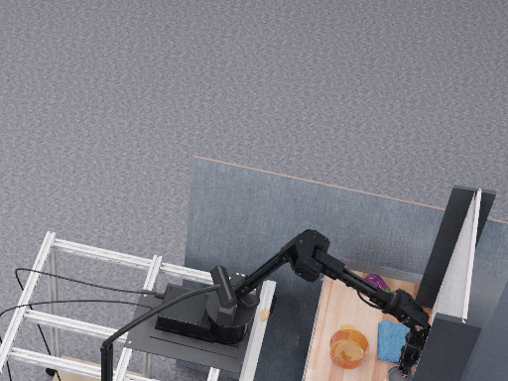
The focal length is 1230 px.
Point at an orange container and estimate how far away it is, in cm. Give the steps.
Location: (344, 351)
Edge pixels: (336, 365), (359, 331)
Apparent size = √((359 - 336)² + (365 - 331)²) = 41 px
True size ≈ 9.2 cm
Distance = focal length × true size / apparent size = 1230 × 9.2 / 41 = 276.0 cm
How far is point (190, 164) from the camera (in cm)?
383.5
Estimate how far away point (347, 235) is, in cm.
279.1
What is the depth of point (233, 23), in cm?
425.9
